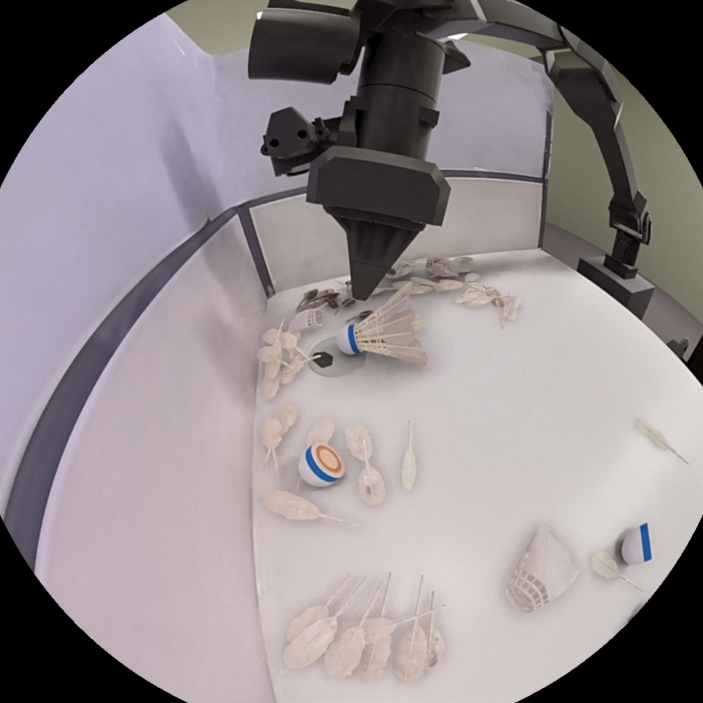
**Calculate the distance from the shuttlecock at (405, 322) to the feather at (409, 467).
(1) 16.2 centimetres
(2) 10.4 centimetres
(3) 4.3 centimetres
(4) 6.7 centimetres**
2

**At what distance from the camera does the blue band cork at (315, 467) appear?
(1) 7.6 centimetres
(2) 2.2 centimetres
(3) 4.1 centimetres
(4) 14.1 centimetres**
4

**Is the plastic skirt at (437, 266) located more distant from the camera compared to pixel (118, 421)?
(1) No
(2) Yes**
2

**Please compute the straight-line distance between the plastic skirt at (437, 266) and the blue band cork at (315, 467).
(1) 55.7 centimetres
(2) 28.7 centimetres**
2

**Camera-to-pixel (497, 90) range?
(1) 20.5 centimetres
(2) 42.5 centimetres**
1

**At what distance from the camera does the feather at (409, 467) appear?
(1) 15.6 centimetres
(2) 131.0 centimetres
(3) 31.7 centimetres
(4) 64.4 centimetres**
1

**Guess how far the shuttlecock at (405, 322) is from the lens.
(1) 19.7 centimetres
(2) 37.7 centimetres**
1

